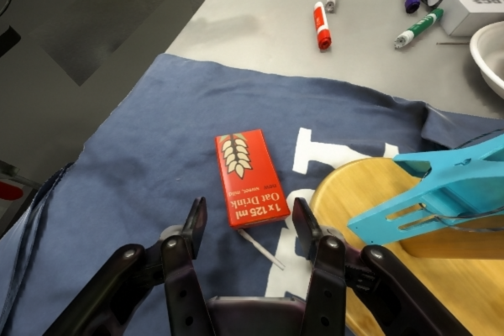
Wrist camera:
Needed: the hand-frame displacement taking the fingertips to the red marker at column 322, row 24. Reply in plain English. -> Move 12.0 centimeters to the right, 17.0 centimeters up and 23.7 centimeters forward.
How far is the green marker at column 427, row 22 from the end effector fingertips? Reply in plain English. -> Distance is 41.2 centimeters.
Which of the surface at column 325, row 49 or the surface at column 349, row 192 is nearest the gripper's fingertips? Reply in plain English. -> That's the surface at column 349, row 192.
